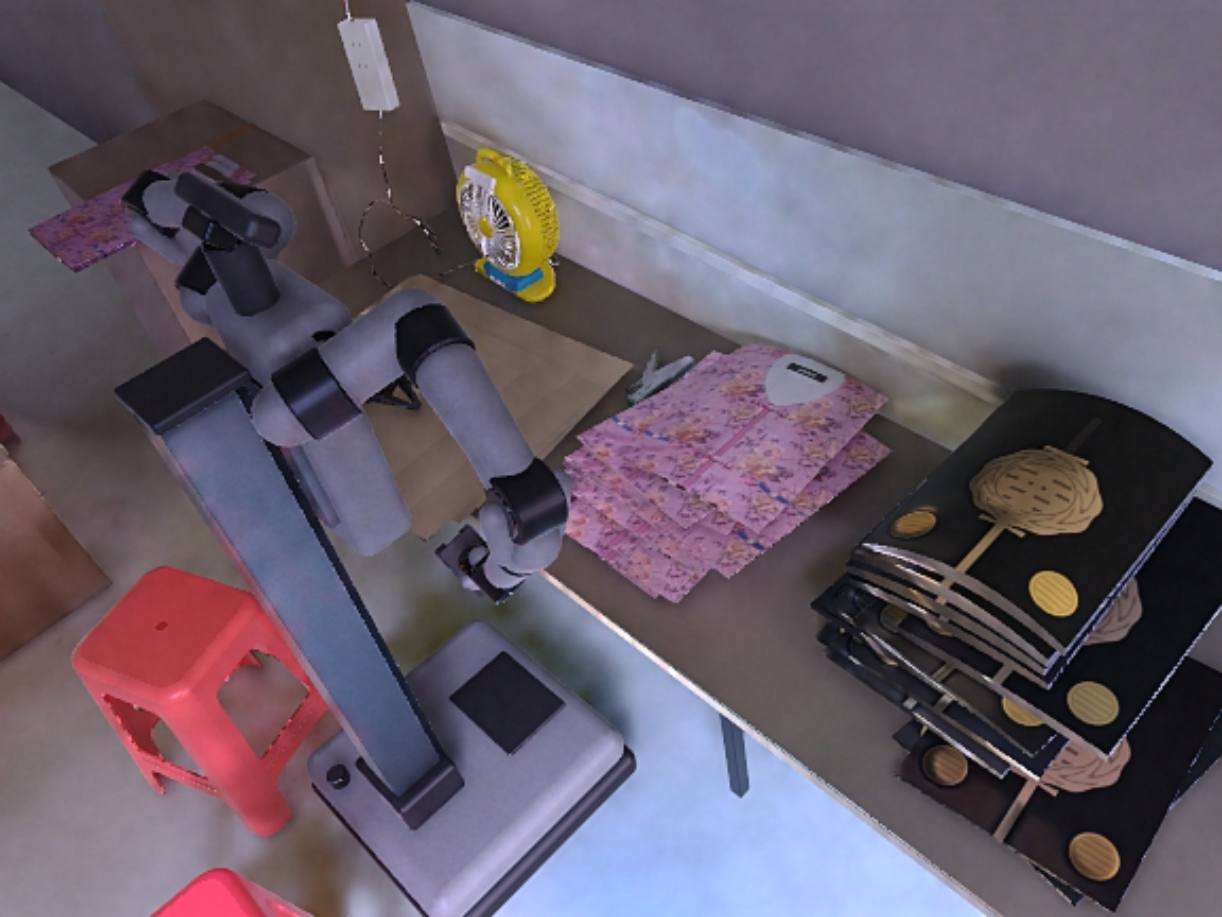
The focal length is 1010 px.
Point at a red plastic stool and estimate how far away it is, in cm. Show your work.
Pixel: (164, 654)
Endpoints: (133, 586), (288, 819)
Size in the image = √((288 - 133)² + (819 - 586)²) = 280 px
Physical size ≈ 58.1 cm
Distance from the camera = focal length × physical size / size in the image = 1010 × 58.1 / 280 = 209.6 cm
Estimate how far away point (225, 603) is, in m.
1.978
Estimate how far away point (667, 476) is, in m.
1.579
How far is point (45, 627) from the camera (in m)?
2.569
